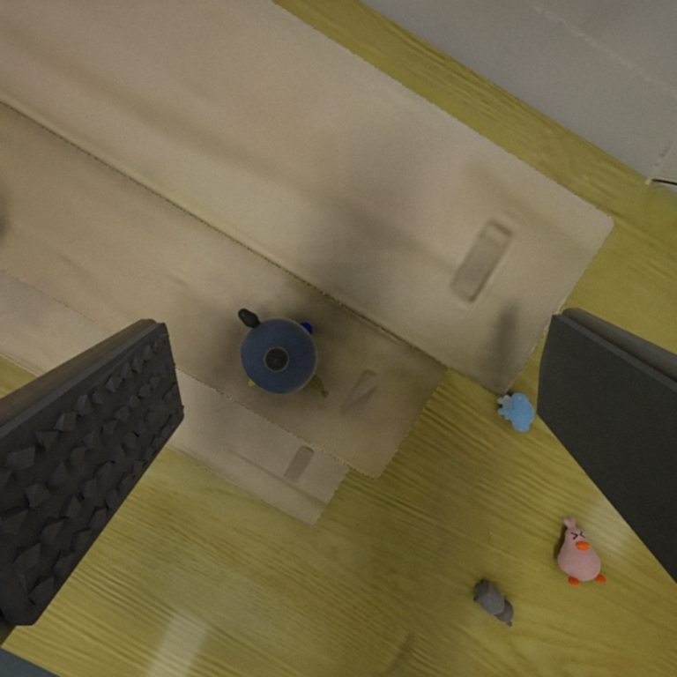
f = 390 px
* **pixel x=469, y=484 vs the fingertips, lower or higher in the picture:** Lower.
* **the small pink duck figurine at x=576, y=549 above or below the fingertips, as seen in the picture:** Below.
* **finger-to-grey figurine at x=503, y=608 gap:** 30.3cm.
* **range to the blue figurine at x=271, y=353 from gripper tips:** 4.1cm.
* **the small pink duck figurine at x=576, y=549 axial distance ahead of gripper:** 13.3cm.
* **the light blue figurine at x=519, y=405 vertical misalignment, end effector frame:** Down 9.7cm.
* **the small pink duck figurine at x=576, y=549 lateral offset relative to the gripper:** Right 16.2cm.
